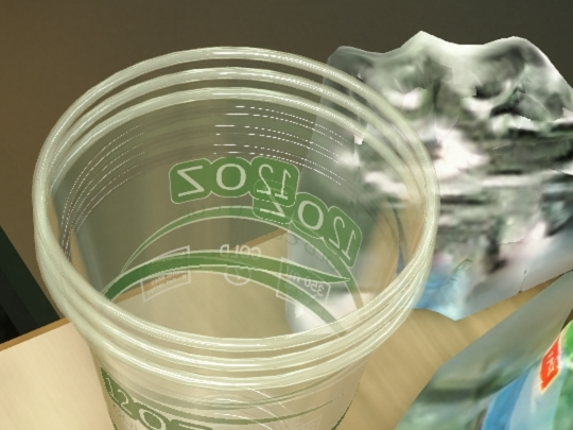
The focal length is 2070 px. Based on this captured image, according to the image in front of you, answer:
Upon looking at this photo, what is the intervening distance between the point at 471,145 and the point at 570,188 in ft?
0.120

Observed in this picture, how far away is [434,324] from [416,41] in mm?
88

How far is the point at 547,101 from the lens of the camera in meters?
0.586

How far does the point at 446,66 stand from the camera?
581mm

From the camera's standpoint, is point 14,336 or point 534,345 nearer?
point 534,345

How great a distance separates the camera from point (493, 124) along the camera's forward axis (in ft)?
1.923

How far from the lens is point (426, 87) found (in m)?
0.580

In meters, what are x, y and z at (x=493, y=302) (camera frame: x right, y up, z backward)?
(0.063, -0.026, -0.625)

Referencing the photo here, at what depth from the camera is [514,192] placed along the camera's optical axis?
59.7 centimetres

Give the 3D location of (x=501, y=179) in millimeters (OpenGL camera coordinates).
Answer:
(62, 10, -594)

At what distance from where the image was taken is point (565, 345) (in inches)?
22.40

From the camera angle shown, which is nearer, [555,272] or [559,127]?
[559,127]

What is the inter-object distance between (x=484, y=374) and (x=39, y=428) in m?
0.128

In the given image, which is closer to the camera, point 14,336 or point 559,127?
point 559,127

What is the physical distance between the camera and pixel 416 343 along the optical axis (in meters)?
0.615

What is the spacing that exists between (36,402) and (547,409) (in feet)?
0.477

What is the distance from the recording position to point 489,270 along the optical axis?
0.613m

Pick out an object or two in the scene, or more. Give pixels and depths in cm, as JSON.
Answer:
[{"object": "plastic wrapper", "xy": [500, 383], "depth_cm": 58.8}]
